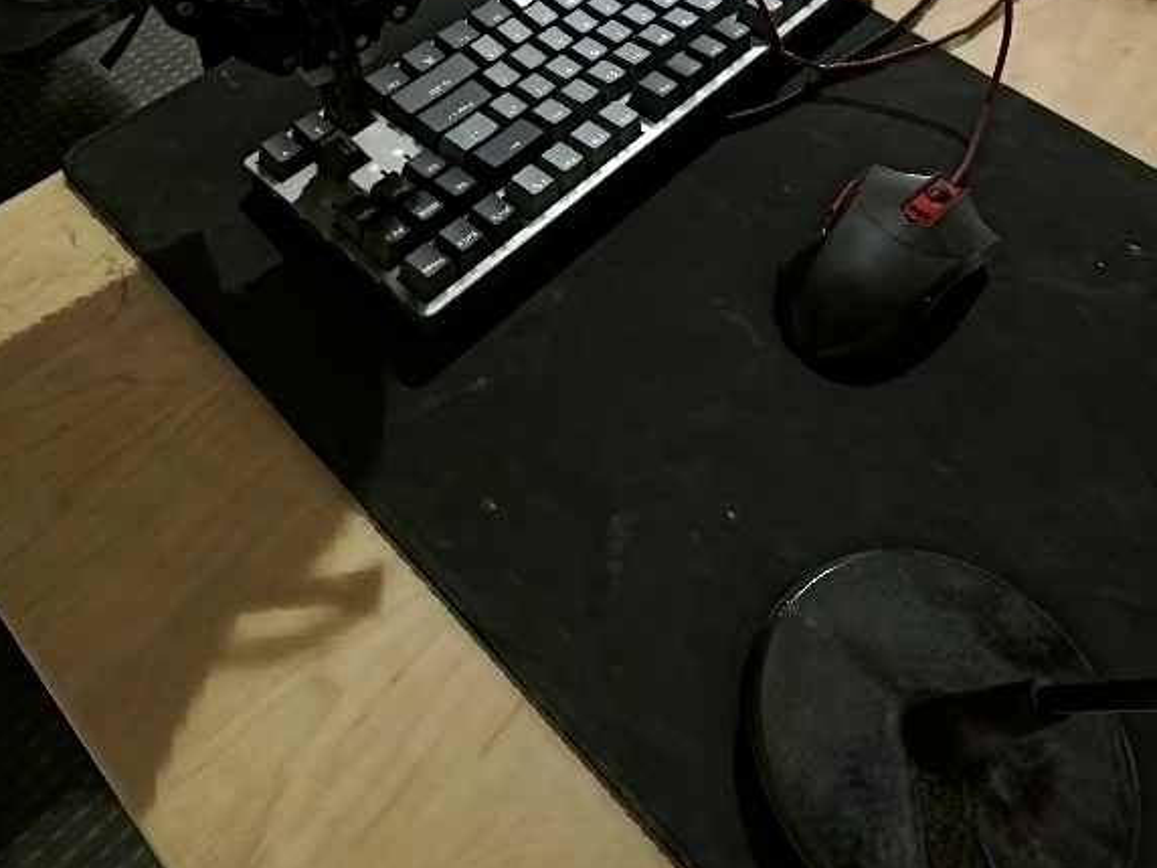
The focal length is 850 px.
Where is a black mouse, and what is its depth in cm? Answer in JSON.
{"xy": [860, 259], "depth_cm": 35.0}
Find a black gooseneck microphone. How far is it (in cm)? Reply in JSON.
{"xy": [1004, 713], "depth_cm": 22.6}
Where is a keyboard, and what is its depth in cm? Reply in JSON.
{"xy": [498, 96], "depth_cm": 40.9}
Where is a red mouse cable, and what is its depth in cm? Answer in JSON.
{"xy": [1006, 31], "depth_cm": 41.1}
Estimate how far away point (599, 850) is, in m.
0.271
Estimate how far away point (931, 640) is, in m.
0.284
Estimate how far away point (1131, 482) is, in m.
0.337
